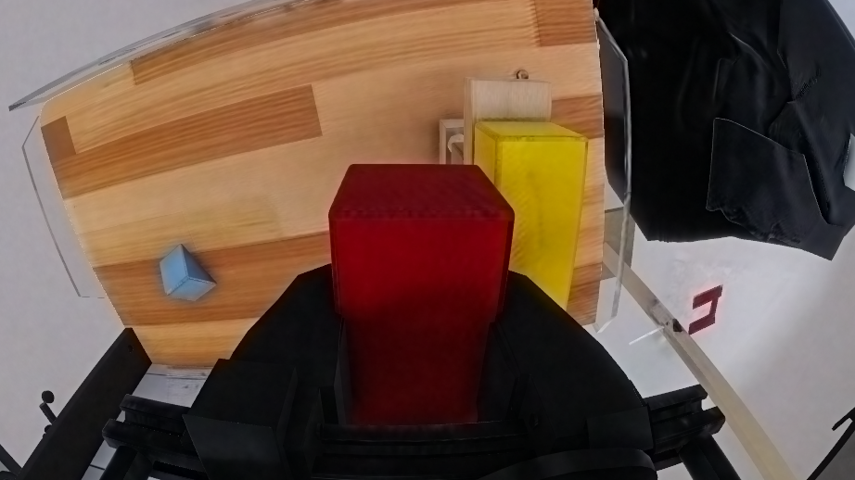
Question: By how much, and which way, is the blue triangular block at 187,273 off to the side of the gripper, in mm? Don't use digits.
Answer: Left: one hundred forty-four millimetres

Question: How far should the end effector advance along its axis to be level with the wooden plank block at 478,92, in mm? Don't use digits.
Answer: Fifty-six millimetres

Question: With 70 millimetres more along my pointing direction, would I still be short of the blue triangular block at 187,273?
Answer: Yep

Question: Gripper aimed at the wooden plank block at 478,92, within 20 millimetres?
Answer: Nope

